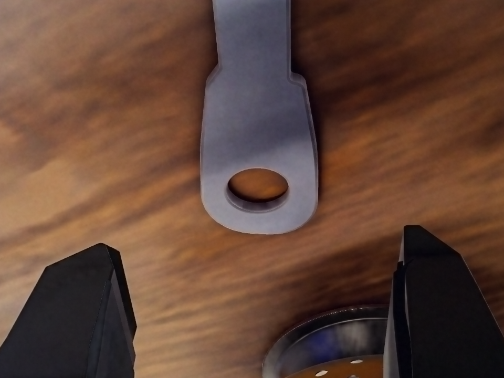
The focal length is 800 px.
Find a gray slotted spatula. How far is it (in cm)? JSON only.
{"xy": [261, 81], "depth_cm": 14.0}
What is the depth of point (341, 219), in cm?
17.0
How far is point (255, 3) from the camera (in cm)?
12.9
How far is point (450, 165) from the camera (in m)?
0.160
